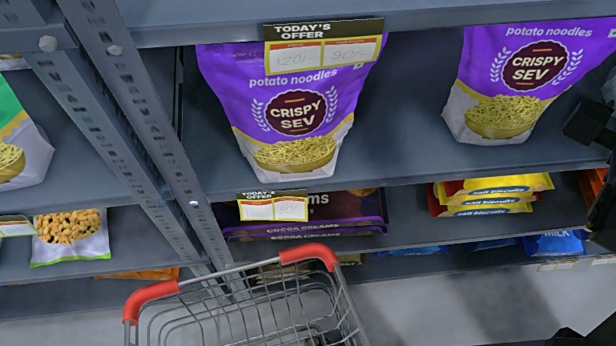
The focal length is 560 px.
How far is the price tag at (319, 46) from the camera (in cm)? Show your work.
Actual span ≈ 10.3 cm
Edges: (264, 50), (381, 43)
Span in the image = sqrt((381 - 264)^2 + (50 - 43)^2) = 117 px
Distance = focal length * actual span / span in the image = 560 * 10.3 / 117 = 49.3 cm
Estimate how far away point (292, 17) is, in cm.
47.0
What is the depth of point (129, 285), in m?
1.426
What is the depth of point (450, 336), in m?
1.506
